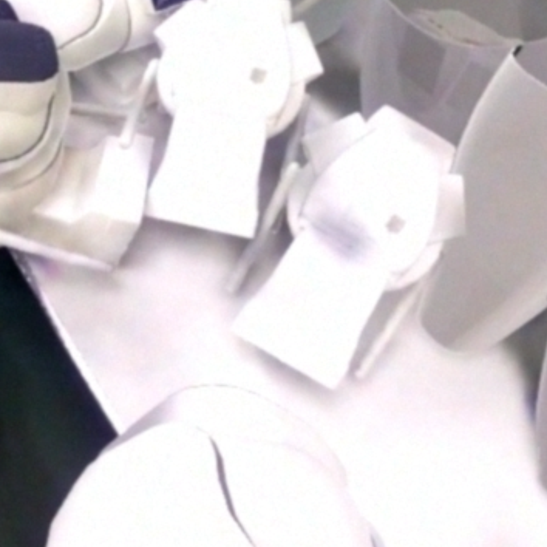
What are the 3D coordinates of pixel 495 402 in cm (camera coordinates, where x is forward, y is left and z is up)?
(45.7, -18.3, -10.1)

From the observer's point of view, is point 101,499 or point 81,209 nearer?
point 101,499

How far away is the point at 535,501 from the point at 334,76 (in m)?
0.442

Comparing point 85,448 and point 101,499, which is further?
point 85,448

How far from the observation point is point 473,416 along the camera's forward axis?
44.6cm

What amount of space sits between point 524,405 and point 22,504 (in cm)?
40.2

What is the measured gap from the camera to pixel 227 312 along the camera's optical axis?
43.4 cm

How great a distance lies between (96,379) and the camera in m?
0.386

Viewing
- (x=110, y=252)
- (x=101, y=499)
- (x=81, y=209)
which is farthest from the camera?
(x=110, y=252)

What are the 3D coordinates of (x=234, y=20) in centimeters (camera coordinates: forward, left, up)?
(37.5, 2.4, 17.0)

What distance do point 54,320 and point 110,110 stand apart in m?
0.157

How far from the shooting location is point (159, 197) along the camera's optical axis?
39.0 centimetres

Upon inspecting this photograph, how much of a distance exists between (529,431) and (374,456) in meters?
0.148

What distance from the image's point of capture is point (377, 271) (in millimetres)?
356

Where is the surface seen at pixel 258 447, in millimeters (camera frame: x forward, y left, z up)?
(130, 3, -39)

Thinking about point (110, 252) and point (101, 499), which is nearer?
point (101, 499)

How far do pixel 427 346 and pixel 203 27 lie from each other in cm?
29.3

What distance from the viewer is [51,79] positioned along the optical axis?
0.961 feet

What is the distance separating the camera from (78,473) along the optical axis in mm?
374

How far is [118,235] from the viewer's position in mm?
388

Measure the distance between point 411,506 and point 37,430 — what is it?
274 millimetres

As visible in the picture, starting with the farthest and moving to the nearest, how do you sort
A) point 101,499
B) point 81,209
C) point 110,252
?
point 110,252 → point 81,209 → point 101,499

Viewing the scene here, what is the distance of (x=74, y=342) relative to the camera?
1.294 ft
